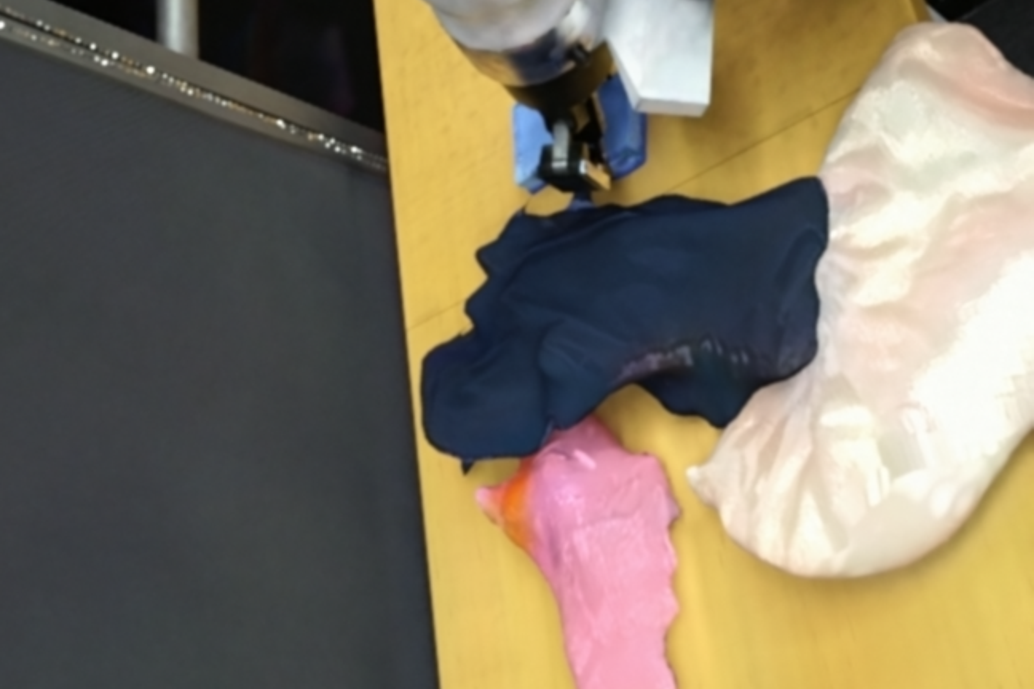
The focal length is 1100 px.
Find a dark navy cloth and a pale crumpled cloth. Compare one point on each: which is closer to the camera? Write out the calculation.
Dark navy cloth: at (624, 287), depth ≈ 66.7 cm
Pale crumpled cloth: at (811, 487), depth ≈ 57.0 cm
Comparison: 57.0 < 66.7
Closer to the camera: pale crumpled cloth
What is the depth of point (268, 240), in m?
0.93
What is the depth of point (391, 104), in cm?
101.2
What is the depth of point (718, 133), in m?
0.73
